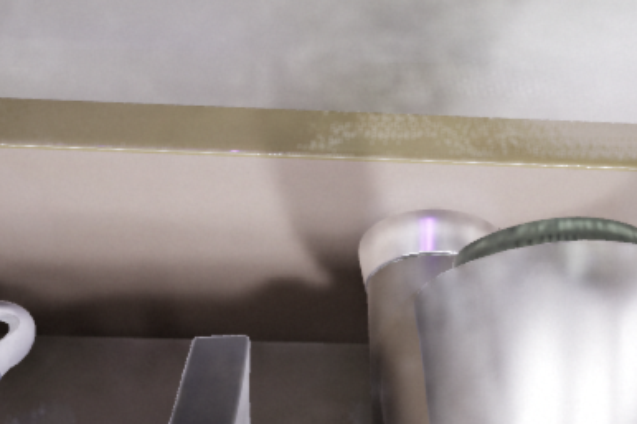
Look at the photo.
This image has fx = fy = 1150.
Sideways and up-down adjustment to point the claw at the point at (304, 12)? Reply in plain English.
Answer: To aim the arm at the point at (304, 12), jog it 5 cm to the left and 1 cm up.
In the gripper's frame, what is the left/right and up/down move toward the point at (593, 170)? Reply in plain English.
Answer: The in-plane displacement from the gripper axis to the point at (593, 170) amounts to 5 cm to the right and 4 cm down.
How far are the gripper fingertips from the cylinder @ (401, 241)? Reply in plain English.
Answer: The separation between the fingertips and the cylinder @ (401, 241) measures 24 cm.
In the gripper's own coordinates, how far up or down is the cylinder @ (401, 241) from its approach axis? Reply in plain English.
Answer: The up/down move of the end effector in its own frame that lines it up with the cylinder @ (401, 241) is 7 cm down.
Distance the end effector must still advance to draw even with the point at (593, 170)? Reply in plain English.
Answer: The remaining forward travel before the fingers are even with the point at (593, 170) is 22 cm.
